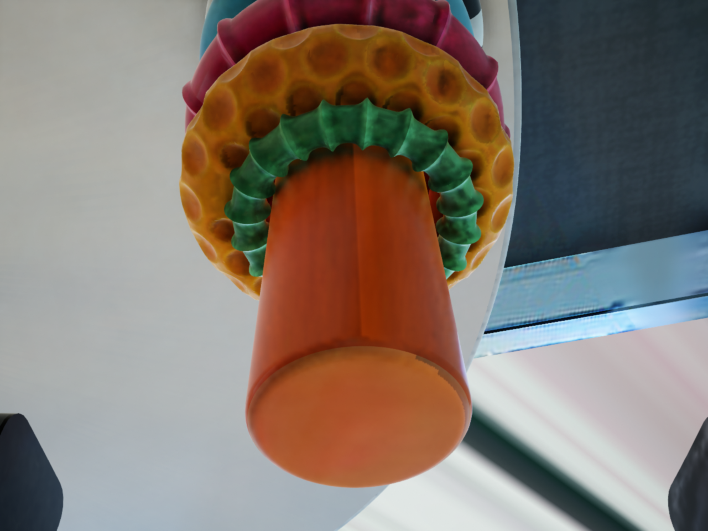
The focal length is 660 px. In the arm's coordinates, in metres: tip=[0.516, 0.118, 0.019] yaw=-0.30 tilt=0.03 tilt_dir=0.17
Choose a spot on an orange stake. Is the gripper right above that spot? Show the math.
Orange stake: at (347, 378)
Going straight down, the gripper lands at: (360, 347)
Offset right in the image: about -0.002 m
Offset up in the image: about -0.006 m
Image right, in the arm's axes = (cos(yaw), sin(yaw)) = (cos(-0.30), sin(-0.30)) = (0.955, -0.296)
Image up, in the arm's axes = (-sin(yaw), cos(yaw)) = (0.296, 0.955)
Move = offset right * image right + offset up * image up = -0.002 * (0.955, -0.296) + (-0.006) * (0.296, 0.955) = (-0.004, -0.005) m
Goal = tip + move = (0.516, 0.118) + (-0.004, -0.005) = (0.512, 0.113) m
Length of the move = sqrt((-0.004)^2 + (-0.005)^2) = 0.006 m
Lined up (within 0.02 m)? 0.006 < 0.02, so yes
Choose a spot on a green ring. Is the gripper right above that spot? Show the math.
Green ring: at (456, 228)
Going straight down, the gripper lands at: (360, 347)
Offset right in the image: about 0.026 m
Offset up in the image: about -0.019 m, after correcting for the viewing angle (in raw pixels, the point is above the landing spot)
Image right, in the arm's axes = (cos(yaw), sin(yaw)) = (cos(-0.30), sin(-0.30)) = (0.955, -0.296)
Image up, in the arm's axes = (-sin(yaw), cos(yaw)) = (0.296, 0.955)
Move = offset right * image right + offset up * image up = 0.026 * (0.955, -0.296) + (-0.019) * (0.296, 0.955) = (0.019, -0.026) m
Goal = tip + move = (0.516, 0.118) + (0.019, -0.026) = (0.535, 0.092) m
Length of the move = sqrt(0.019^2 + (-0.026)^2) = 0.032 m
Lined up (within 0.02 m)? 0.032 >= 0.02, so no
